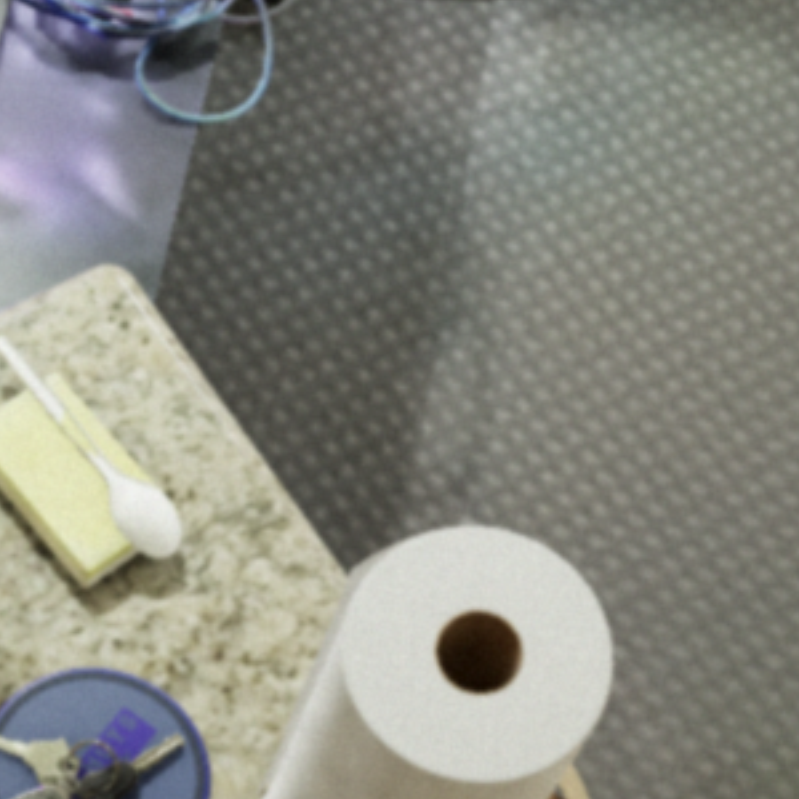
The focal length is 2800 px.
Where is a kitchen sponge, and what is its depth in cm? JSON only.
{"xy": [33, 454], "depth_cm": 161.5}
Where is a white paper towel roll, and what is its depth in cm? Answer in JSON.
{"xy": [422, 739], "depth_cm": 126.7}
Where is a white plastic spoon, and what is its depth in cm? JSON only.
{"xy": [139, 512], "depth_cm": 159.2}
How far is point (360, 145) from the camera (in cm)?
297.0
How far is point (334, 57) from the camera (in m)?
3.022
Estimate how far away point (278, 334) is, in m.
2.847
